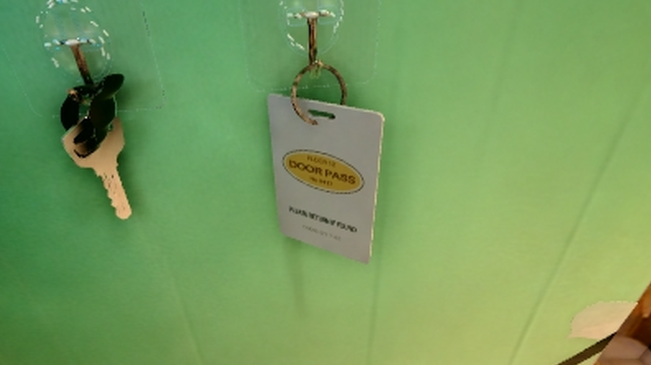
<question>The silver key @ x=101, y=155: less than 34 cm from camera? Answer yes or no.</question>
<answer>Yes.</answer>
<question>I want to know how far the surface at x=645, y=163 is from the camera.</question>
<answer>23.4 cm.</answer>
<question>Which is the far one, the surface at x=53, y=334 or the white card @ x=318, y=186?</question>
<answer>The surface at x=53, y=334.</answer>
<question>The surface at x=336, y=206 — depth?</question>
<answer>18.7 cm.</answer>
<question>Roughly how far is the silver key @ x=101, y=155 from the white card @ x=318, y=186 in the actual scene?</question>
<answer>10.0 cm.</answer>
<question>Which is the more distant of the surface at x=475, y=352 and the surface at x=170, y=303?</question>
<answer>The surface at x=475, y=352.</answer>
